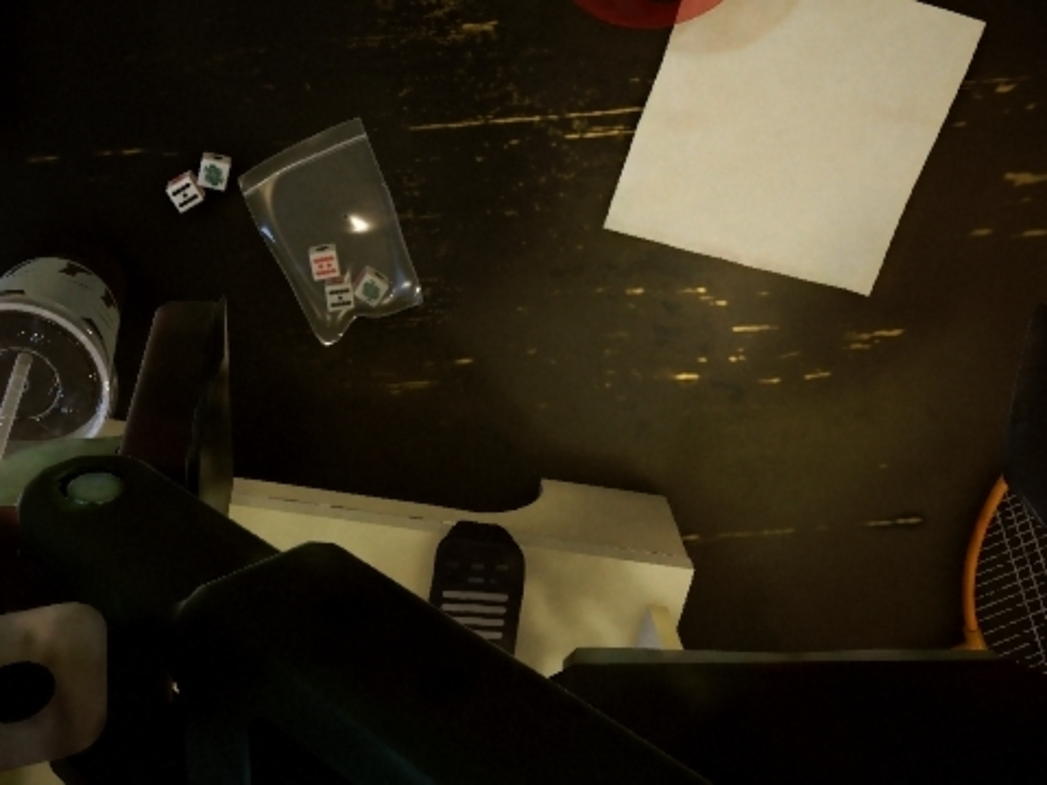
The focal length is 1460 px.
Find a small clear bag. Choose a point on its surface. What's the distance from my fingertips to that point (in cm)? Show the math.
Where the fingertips would meet: pixel (603, 332), depth ≈ 17.0 cm
Small clear bag: pixel (371, 273), depth ≈ 83.6 cm
Forward = object depth − fingertip depth = 83.6 − 17.0 = 66.6 cm
Right of the fingertips ≈ -1.7 cm
Down from the fingertips ≈ -6.1 cm
Total distance = √(forward² + right² + down²) = √(66.6² + (-1.7)² + (-6.1)²) = 66.9 cm
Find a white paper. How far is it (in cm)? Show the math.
Pixel: (736, 140)
Opposite edges: (656, 77), (922, 168)
Apparent size = √((922 − 656)² + (168 − 77)²) = 281 px
Real size ≈ 16.5 cm
Distance = focal length × real size / apparent size = 1460 × 16.5 / 281 = 85.7 cm
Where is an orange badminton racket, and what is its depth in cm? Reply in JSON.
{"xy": [973, 631], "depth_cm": 94.7}
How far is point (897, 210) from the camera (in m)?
0.84
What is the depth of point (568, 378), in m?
0.88
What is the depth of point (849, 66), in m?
0.81
